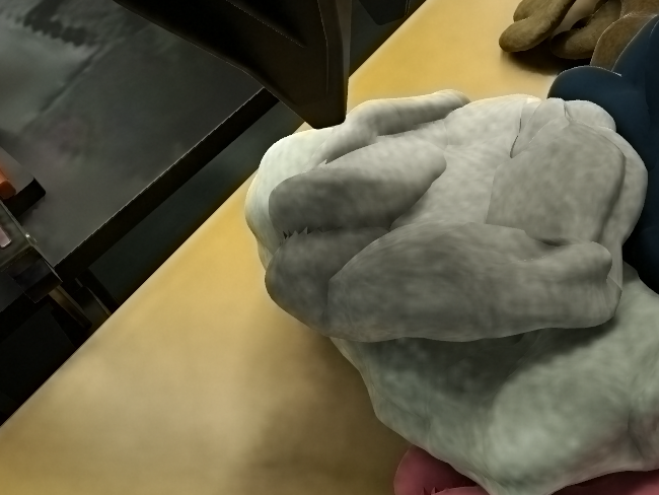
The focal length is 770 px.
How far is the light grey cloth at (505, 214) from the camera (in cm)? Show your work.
Real size: about 12.0 cm
Edges: (269, 217), (640, 213)
Size in the image = sqrt((640 - 269)^2 + (217 - 213)^2) = 371 px
Distance = focal length * real size / size in the image = 770 * 12.0 / 371 = 24.9 cm
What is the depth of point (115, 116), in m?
0.421
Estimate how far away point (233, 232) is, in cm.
38.0
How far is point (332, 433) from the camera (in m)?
0.314
